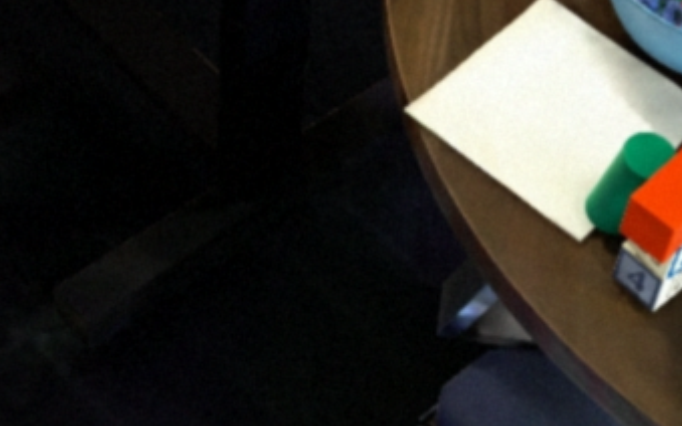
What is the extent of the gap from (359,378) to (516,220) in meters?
1.158

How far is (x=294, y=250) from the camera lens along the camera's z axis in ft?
7.057

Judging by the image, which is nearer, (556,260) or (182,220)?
(556,260)

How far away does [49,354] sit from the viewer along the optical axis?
2.046m

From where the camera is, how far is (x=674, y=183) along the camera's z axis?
823 millimetres

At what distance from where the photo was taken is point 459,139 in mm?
938

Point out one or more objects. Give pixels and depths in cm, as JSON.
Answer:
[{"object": "white paper", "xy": [536, 93], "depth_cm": 95.9}]

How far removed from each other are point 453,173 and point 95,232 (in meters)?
1.271

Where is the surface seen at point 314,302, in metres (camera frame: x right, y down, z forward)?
(-0.031, 0.108, 2.110)

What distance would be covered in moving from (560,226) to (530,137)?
0.189ft

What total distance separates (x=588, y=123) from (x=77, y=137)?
1.361 metres

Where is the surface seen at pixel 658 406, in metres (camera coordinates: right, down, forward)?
(0.157, 0.096, 0.855)

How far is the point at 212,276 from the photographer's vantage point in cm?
212.2

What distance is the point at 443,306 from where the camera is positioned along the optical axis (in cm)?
138.3

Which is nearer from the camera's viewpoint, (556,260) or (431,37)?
(556,260)

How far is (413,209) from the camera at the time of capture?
7.208ft

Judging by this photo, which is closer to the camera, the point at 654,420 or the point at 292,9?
the point at 654,420

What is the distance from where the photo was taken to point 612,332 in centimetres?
87.8
